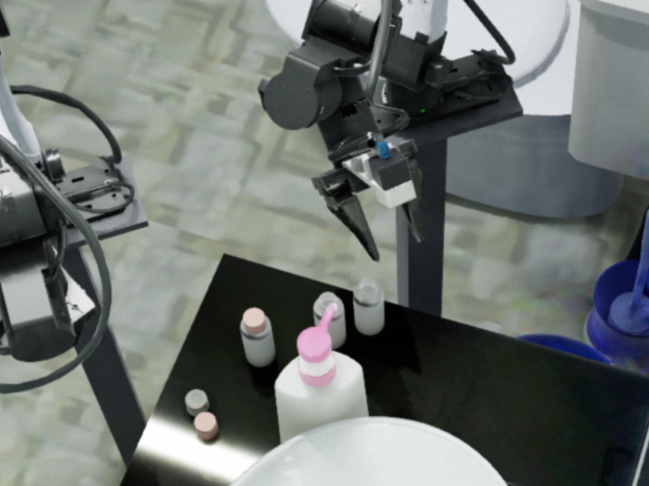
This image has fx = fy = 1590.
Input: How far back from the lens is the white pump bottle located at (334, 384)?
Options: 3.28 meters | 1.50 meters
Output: 1.50 meters
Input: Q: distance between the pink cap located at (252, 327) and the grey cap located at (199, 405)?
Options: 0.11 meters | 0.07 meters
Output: 0.11 meters
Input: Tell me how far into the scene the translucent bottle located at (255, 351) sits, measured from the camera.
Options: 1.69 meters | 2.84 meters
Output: 1.69 meters
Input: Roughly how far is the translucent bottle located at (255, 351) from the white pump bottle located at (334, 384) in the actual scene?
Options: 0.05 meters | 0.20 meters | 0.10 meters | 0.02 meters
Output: 0.20 meters
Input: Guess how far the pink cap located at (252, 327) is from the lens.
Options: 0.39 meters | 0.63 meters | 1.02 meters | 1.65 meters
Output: 1.65 meters
